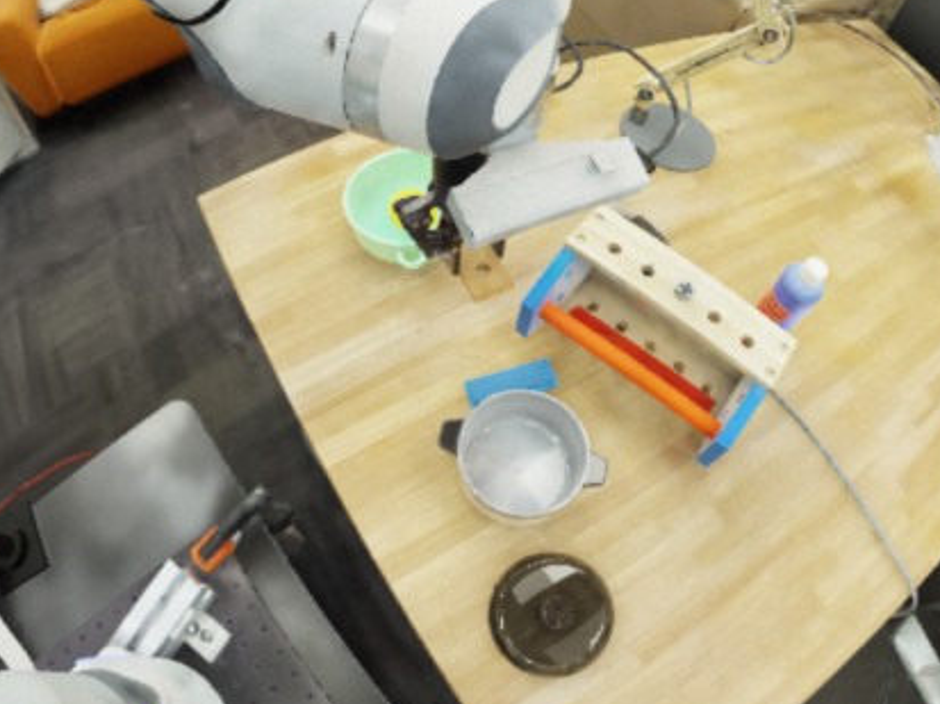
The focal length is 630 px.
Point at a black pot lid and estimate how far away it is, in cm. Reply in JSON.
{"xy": [556, 627], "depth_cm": 55.7}
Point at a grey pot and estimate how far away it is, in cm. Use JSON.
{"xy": [531, 454], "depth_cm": 64.4}
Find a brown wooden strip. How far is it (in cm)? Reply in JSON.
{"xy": [483, 290], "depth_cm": 54.2}
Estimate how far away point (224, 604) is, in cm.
54.1
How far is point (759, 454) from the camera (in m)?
0.684
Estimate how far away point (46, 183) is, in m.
1.554
